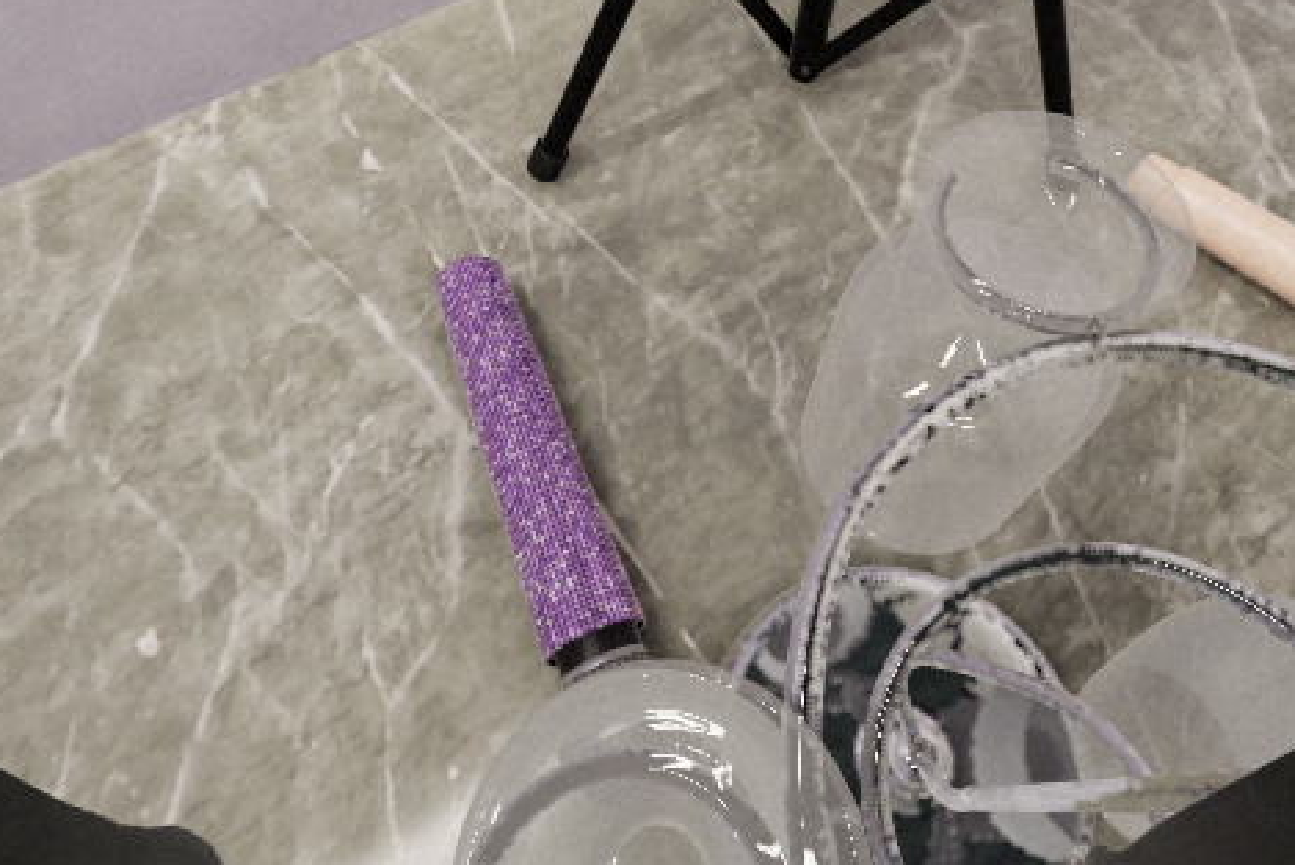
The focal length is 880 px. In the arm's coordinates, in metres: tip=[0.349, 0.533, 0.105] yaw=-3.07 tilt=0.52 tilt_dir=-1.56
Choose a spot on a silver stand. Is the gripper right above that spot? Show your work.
Silver stand: pixel (923, 697)
Where the gripper would land: (645, 824)
Offset right in the image ≈ 0.101 m
Offset up in the image ≈ 0.041 m
Image right, in the arm's axes = (cos(yaw), sin(yaw)) = (cos(-3.07), sin(-3.07)) = (-0.997, -0.072)
Image up, in the arm's axes = (-sin(yaw), cos(yaw)) = (0.072, -0.997)
Move = offset right × image right + offset up × image up = 0.101 × (-0.997, -0.072) + 0.041 × (0.072, -0.997) = (-0.098, -0.048) m
New position = tip + move = (0.349, 0.533) + (-0.098, -0.048) = (0.251, 0.485) m
Distance to move = √((-0.098)² + (-0.048)²) = 0.109 m
Lined up (within 0.02 m)? 0.109 ≥ 0.02, so no
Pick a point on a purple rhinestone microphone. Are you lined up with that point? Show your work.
Purple rhinestone microphone: pixel (570, 592)
Where the gripper would land: (645, 824)
Offset right in the image ≈ -0.032 m
Offset up in the image ≈ 0.074 m
Image right, in the arm's axes = (cos(yaw), sin(yaw)) = (cos(-3.07), sin(-3.07)) = (-0.997, -0.072)
Image up, in the arm's axes = (-sin(yaw), cos(yaw)) = (0.072, -0.997)
Move = offset right × image right + offset up × image up = -0.032 × (-0.997, -0.072) + 0.074 × (0.072, -0.997) = (0.037, -0.071) m
New position = tip + move = (0.349, 0.533) + (0.037, -0.071) = (0.386, 0.462) m
Distance to move = √(0.037² + (-0.071)²) = 0.080 m
Lined up (within 0.02 m)? 0.080 ≥ 0.02, so no
